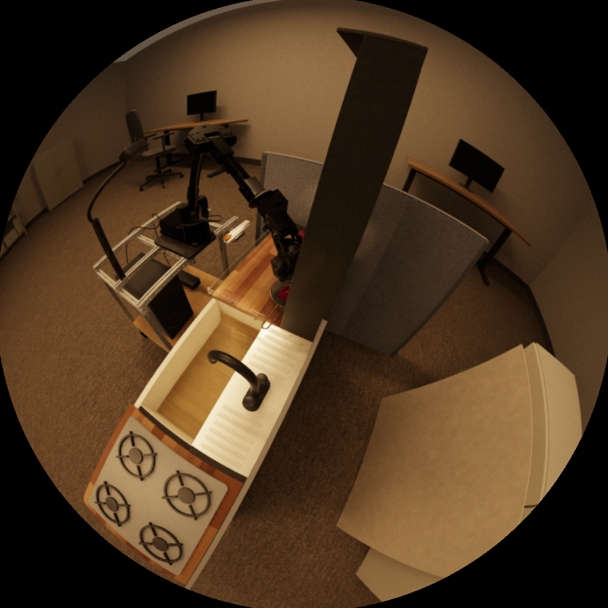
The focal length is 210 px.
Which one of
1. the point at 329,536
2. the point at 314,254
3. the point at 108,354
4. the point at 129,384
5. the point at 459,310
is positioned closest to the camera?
the point at 314,254

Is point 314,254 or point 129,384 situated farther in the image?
point 129,384

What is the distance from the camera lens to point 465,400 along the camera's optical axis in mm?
483

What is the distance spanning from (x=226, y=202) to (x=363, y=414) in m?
2.069

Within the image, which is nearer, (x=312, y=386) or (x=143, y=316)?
(x=143, y=316)

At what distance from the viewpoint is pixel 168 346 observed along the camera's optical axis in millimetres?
674

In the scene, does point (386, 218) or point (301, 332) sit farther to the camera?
point (386, 218)

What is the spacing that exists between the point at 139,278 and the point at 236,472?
0.689m

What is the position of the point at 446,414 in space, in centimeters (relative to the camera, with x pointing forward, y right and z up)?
(52.1, 46.9, -36.4)

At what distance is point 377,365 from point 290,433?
1.837 ft

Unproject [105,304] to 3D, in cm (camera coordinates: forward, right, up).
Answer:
(95.6, -128.7, -0.2)

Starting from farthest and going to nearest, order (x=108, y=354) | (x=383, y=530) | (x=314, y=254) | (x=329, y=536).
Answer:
1. (x=108, y=354)
2. (x=329, y=536)
3. (x=383, y=530)
4. (x=314, y=254)

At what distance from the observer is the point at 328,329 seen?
1115 millimetres

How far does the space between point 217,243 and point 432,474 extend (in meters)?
1.728

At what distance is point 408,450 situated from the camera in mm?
565

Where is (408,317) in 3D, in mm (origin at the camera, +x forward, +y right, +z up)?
(865, 463, -59)

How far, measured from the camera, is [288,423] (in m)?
0.808

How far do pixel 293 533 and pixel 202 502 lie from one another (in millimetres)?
648

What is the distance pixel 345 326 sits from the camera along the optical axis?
105.6 centimetres

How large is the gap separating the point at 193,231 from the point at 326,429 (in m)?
0.913

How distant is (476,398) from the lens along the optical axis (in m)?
0.447

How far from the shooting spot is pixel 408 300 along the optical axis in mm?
808

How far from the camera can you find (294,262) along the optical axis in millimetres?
385
